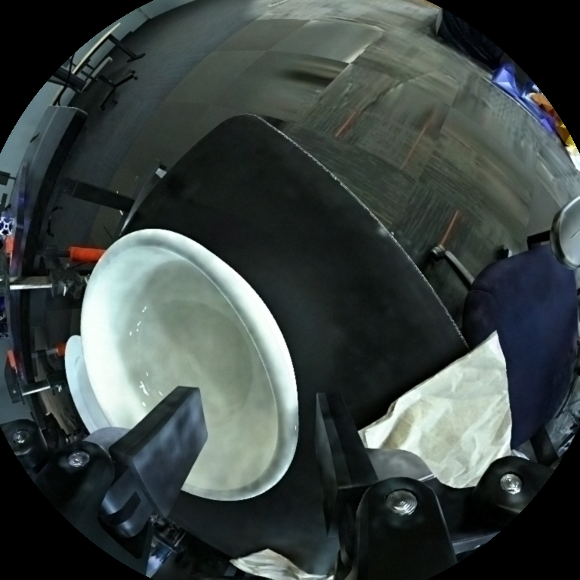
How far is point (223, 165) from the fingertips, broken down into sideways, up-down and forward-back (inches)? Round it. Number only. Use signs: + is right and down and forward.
-1, -5, 3
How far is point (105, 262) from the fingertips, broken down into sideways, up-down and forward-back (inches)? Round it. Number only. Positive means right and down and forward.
-3, -2, 1
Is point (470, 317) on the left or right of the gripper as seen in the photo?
right
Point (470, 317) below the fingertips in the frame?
no
